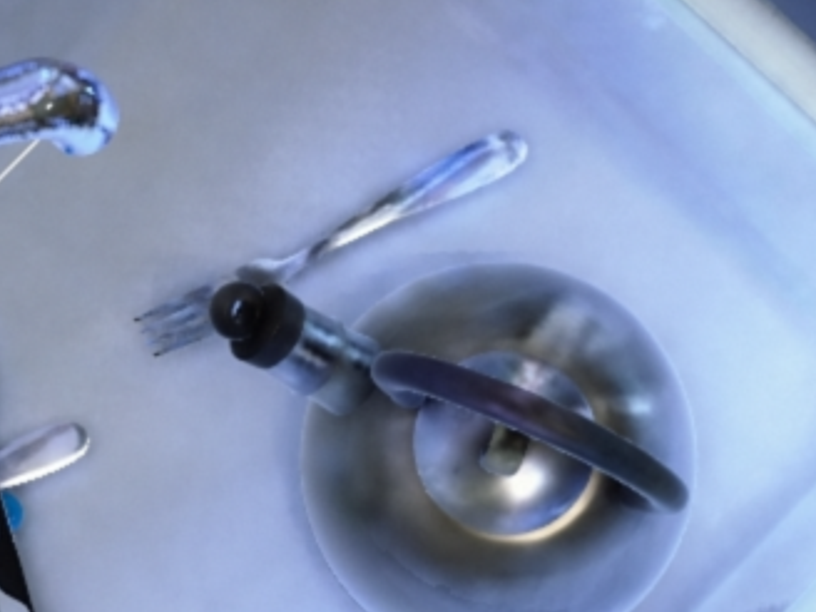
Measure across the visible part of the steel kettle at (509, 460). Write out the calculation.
Real span ≈ 18.1 cm
Opposite edges: (301, 477), (696, 445)
Span in the image = √((696 − 301)² + (477 − 445)²) = 396 px
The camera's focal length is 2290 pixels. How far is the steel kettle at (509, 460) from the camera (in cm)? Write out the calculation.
Distance = focal length × real span / span in the image = 2290 × 18.1 / 396 = 104.7 cm
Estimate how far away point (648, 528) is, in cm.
102.2
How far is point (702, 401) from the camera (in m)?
1.144
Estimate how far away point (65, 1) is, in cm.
110.4
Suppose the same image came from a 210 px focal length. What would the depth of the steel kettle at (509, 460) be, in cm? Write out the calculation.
Distance = focal length × real span / span in the image = 210 × 18.1 / 396 = 9.6 cm
